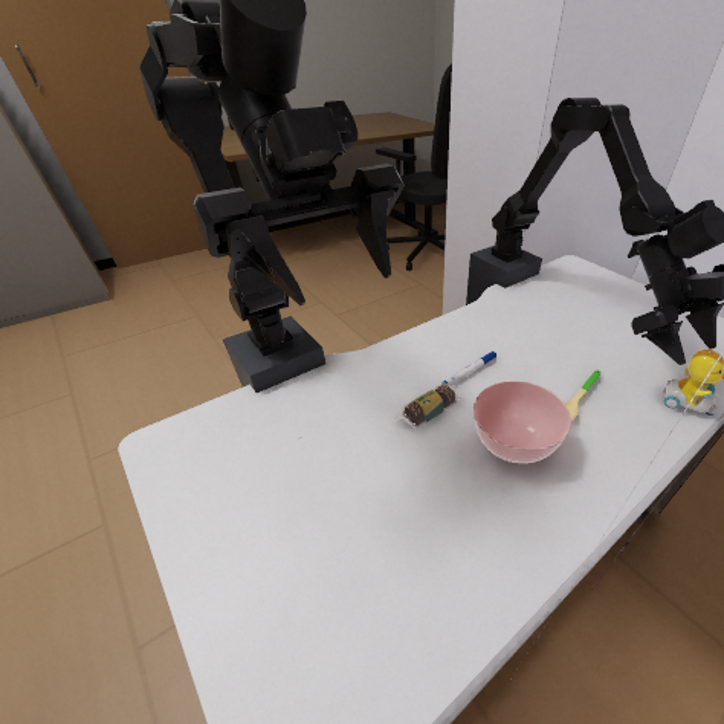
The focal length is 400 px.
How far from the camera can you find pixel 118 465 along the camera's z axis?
1679 mm

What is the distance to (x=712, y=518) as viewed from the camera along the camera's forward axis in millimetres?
1105

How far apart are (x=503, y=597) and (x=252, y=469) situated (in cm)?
40.3

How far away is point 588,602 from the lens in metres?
0.989

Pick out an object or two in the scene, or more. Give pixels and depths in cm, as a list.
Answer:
- pink bowl (524,420): 61.9 cm
- chocolate snack pack (428,402): 65.5 cm
- yellow duck toy (700,362): 55.1 cm

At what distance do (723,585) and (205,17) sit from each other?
1662 mm

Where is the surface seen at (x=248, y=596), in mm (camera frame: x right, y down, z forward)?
(-124, 283, 483)

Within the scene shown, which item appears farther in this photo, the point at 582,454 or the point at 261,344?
the point at 261,344

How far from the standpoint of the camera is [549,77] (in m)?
1.046

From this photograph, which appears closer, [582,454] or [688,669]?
[582,454]

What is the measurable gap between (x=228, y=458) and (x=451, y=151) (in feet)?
4.358

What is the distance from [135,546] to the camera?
1.391m

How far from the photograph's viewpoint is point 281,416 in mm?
719

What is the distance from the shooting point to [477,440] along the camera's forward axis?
61.7 centimetres

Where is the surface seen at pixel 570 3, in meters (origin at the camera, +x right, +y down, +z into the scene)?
(0.519, -0.850, 0.942)

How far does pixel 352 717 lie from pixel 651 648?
1.045 m

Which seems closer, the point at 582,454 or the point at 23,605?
the point at 582,454

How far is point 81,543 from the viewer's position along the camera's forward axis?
1.431 m
